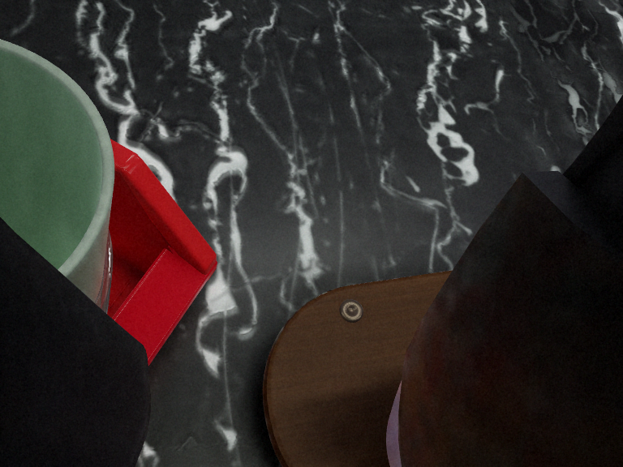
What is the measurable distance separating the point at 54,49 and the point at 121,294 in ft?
0.50

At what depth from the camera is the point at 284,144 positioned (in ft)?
1.17

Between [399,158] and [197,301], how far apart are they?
140 millimetres

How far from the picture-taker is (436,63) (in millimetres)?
407

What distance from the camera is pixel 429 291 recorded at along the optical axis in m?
0.30

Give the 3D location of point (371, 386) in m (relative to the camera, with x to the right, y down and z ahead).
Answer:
(0.025, 0.063, 0.272)

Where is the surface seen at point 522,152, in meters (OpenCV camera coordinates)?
(0.124, -0.047, 0.386)

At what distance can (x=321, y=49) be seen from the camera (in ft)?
1.29

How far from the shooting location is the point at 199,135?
34.8 centimetres

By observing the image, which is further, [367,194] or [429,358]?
[367,194]

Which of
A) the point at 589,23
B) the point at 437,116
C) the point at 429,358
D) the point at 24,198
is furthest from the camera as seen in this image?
the point at 589,23

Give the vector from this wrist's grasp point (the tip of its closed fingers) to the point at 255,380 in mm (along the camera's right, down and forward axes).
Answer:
(-21, 53, 198)

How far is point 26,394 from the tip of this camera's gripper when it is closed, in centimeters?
4.1

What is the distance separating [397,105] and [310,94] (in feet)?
0.17

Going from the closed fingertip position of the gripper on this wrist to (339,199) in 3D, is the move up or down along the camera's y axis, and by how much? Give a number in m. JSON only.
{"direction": "up", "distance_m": 0.031}

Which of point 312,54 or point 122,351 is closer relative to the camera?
point 122,351

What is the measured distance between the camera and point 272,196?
1.114 ft

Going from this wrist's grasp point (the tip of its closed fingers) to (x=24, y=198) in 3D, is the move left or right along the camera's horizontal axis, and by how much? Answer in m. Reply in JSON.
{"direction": "left", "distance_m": 0.096}

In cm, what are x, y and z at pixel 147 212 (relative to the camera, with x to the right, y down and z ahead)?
(-6.4, -0.8, 25.6)

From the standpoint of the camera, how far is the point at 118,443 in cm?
8.6

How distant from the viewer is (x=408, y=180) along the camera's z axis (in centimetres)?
36.1

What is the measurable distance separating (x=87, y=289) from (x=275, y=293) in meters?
0.15

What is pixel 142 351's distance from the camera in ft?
0.32

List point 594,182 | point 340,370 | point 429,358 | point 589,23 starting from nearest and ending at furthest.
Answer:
point 594,182, point 429,358, point 340,370, point 589,23

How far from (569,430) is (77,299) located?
52mm

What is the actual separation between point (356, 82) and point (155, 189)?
177 millimetres

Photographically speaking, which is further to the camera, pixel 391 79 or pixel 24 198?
pixel 391 79
